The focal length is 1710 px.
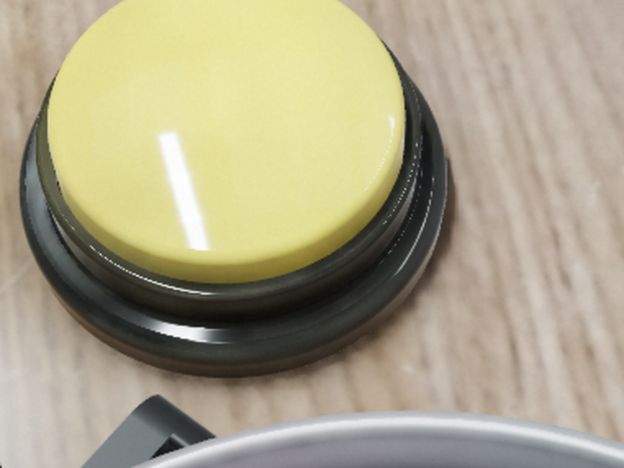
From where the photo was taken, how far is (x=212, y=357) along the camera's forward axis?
33.6 centimetres

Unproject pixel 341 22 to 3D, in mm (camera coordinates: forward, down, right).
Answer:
(347, -43, 6)

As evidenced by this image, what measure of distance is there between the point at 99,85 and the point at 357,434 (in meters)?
0.259

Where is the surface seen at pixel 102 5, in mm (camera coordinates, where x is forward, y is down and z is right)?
(394, -52, -48)

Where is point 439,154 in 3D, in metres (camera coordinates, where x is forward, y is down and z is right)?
(0.358, -0.017, 0.027)

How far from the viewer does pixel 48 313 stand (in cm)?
35.3

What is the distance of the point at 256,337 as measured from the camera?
0.335 meters

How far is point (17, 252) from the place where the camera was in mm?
361

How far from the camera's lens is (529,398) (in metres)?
0.340

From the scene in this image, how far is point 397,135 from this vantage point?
335 millimetres

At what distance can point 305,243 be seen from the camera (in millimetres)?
323

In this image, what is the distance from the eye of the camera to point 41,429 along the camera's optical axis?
0.340 meters

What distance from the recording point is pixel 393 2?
0.393 meters

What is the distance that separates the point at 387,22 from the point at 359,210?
7.7 centimetres
